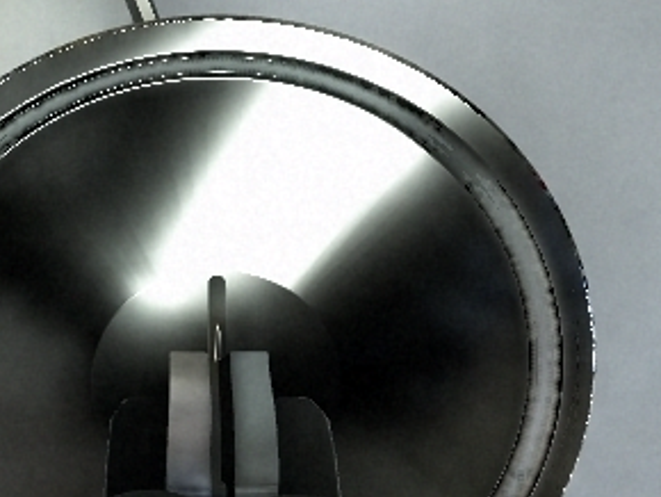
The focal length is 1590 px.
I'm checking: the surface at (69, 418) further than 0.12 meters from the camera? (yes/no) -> Yes
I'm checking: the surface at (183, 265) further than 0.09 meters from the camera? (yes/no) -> Yes
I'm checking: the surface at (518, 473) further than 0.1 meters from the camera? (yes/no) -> Yes
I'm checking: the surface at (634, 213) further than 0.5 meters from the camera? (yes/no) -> No
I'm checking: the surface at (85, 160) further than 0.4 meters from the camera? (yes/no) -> No
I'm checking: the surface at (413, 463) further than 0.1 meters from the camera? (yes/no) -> Yes
